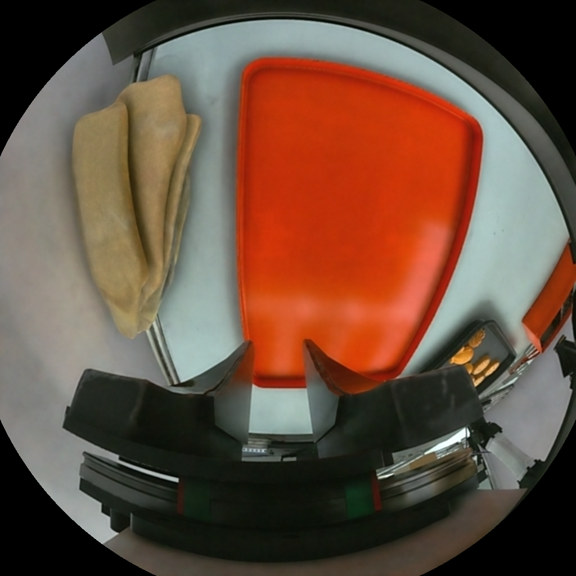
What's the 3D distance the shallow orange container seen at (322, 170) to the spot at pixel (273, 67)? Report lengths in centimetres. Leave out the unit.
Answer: 9.0
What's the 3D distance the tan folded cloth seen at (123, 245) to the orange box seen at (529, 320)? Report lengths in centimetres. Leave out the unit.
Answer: 62.0
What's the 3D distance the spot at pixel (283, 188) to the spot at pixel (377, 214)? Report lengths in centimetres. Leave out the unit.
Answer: 7.8
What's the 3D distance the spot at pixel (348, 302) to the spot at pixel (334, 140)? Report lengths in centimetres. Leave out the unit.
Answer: 14.5
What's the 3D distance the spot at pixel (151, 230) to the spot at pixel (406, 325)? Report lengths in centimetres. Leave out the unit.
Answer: 27.0
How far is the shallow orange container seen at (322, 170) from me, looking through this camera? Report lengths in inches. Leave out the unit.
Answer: 5.6
